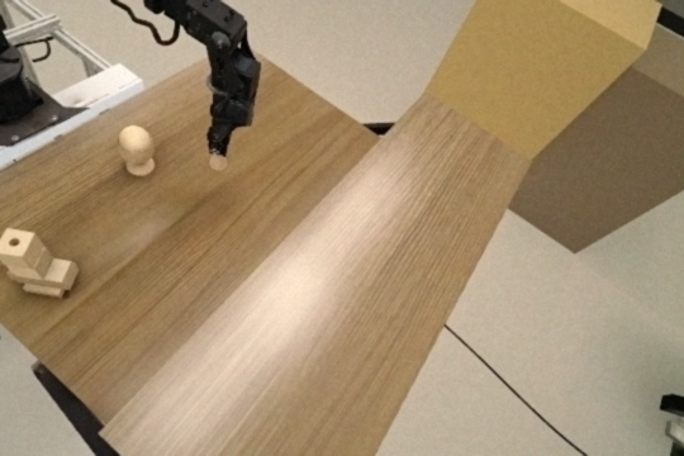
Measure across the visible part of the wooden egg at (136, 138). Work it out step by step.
Physical size ~ 4.1 cm
Edges: (119, 138), (150, 138)
Size in the image = 150 - 119 = 31 px
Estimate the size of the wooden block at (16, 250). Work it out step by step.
Physical size ~ 4.2 cm
Edges: (9, 265), (26, 232)
Size in the image = sqrt((26 - 9)**2 + (265 - 232)**2) = 37 px
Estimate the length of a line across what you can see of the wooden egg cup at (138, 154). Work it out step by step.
Physical size ~ 4.1 cm
Edges: (123, 157), (153, 153)
Size in the image = sqrt((153 - 123)**2 + (157 - 153)**2) = 30 px
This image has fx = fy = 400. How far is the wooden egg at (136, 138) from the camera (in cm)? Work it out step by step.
Distance from the camera = focal length * physical size / size in the image = 400 * 4.1 / 31 = 52.9 cm
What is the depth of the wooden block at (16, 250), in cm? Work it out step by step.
Distance from the camera = focal length * physical size / size in the image = 400 * 4.2 / 37 = 45.4 cm
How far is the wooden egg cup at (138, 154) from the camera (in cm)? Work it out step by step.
Distance from the camera = focal length * physical size / size in the image = 400 * 4.1 / 30 = 54.7 cm
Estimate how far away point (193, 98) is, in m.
0.719
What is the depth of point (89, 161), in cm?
60.6
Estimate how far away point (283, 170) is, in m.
0.678
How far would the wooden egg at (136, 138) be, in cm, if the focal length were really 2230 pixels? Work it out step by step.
Distance from the camera = focal length * physical size / size in the image = 2230 * 4.1 / 31 = 294.9 cm
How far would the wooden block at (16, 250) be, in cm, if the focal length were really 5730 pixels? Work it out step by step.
Distance from the camera = focal length * physical size / size in the image = 5730 * 4.2 / 37 = 650.4 cm
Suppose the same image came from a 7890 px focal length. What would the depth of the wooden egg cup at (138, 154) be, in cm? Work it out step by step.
Distance from the camera = focal length * physical size / size in the image = 7890 * 4.1 / 30 = 1078.3 cm
